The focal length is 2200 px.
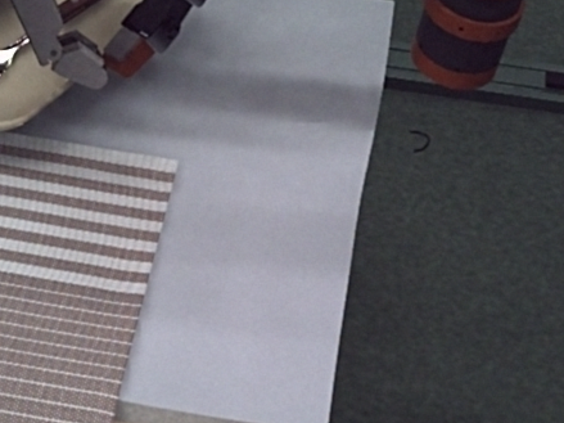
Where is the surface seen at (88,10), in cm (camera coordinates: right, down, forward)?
(-14.9, -15.4, 169.1)

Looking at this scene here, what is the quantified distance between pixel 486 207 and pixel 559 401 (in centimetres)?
32.8

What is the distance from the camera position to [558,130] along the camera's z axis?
2.795 meters

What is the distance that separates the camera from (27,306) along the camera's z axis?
1.481 m

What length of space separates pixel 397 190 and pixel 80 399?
128.0 cm

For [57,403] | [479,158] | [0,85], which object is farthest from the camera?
[479,158]

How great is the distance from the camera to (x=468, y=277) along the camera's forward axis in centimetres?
255.8

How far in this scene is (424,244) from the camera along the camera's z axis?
259.3 cm

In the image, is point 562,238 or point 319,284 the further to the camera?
point 562,238

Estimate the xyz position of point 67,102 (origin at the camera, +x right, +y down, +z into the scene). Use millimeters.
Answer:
(-162, -83, 1662)

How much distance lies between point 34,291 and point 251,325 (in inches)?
5.89

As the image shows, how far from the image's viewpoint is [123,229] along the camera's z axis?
1.553 m

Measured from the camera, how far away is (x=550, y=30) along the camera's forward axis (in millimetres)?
2964

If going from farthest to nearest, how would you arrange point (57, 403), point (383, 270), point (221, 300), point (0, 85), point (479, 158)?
point (479, 158)
point (383, 270)
point (0, 85)
point (221, 300)
point (57, 403)

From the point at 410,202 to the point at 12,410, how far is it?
1.287 meters

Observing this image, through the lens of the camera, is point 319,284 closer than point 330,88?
Yes

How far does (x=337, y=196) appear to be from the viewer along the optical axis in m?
1.613

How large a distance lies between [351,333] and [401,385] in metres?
0.092

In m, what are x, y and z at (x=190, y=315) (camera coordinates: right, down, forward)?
(-0.062, 0.071, 1.497)

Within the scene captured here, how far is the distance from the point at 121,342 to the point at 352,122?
31.3 cm

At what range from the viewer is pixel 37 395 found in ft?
4.663

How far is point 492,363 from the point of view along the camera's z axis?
2452 mm

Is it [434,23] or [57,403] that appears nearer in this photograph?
[57,403]
